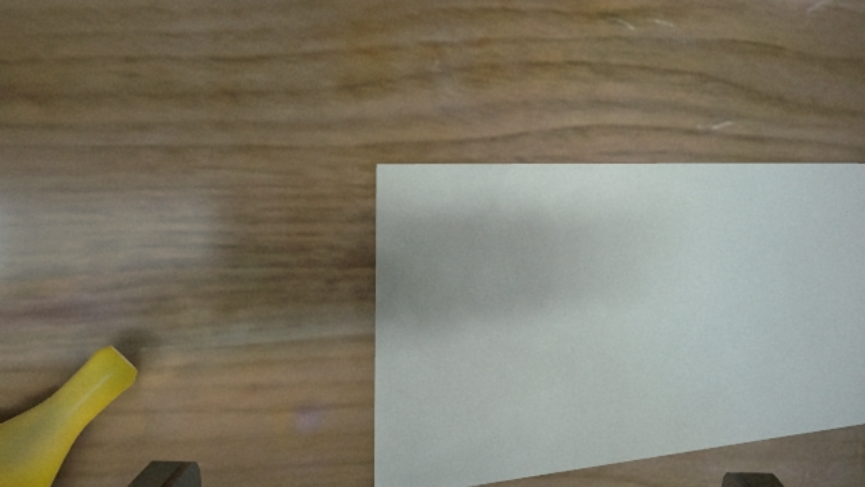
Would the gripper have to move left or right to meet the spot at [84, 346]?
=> Left
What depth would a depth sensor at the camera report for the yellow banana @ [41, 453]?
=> 21.0 cm
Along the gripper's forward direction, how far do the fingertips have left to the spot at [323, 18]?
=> 10.7 cm
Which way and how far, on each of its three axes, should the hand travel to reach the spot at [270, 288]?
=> Left 5.5 cm, up 1.9 cm, forward 10.0 cm
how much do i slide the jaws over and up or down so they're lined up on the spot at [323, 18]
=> Left 3.9 cm, up 9.4 cm
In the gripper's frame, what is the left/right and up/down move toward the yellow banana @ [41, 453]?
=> Left 10.0 cm, down 1.3 cm
